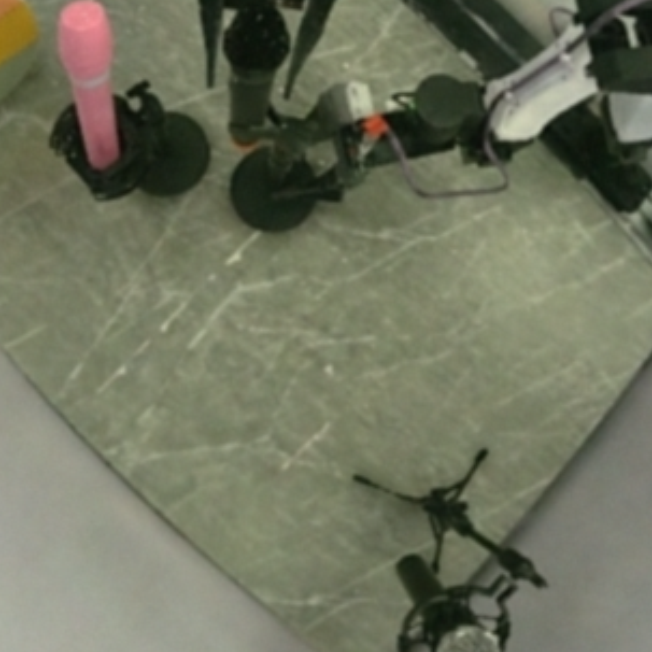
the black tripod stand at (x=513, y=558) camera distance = 52 centimetres
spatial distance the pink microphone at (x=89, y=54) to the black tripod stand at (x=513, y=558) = 54 centimetres
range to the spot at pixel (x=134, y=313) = 79 centimetres
